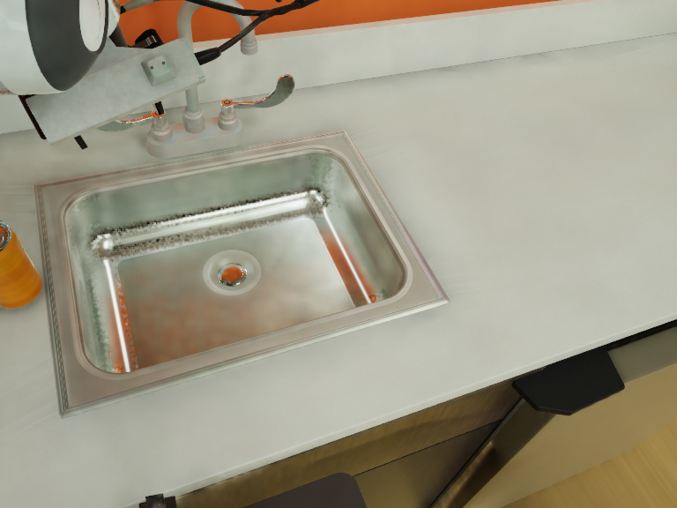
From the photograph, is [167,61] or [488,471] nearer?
[167,61]

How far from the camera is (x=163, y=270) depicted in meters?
0.872

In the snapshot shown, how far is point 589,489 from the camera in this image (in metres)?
1.487

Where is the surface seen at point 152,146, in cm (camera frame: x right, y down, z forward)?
(-28.0, -16.1, 85.3)

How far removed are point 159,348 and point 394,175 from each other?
437 millimetres

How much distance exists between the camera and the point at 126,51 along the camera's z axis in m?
0.458

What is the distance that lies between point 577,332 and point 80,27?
663 mm

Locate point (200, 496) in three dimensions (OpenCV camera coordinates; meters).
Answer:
(-0.150, 0.263, 0.615)

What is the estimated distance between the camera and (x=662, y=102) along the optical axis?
3.623 feet

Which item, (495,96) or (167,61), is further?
(495,96)

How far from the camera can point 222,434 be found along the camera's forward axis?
0.612m

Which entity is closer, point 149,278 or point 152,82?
point 152,82

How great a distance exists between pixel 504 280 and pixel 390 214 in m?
0.188

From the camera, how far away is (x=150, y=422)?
61.2 cm

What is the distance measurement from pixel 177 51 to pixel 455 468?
2.858 feet

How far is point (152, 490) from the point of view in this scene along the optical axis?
22.42 inches

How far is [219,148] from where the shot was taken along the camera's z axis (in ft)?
2.915

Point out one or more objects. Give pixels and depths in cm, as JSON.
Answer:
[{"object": "faucet handle", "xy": [288, 85], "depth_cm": 85.7}]
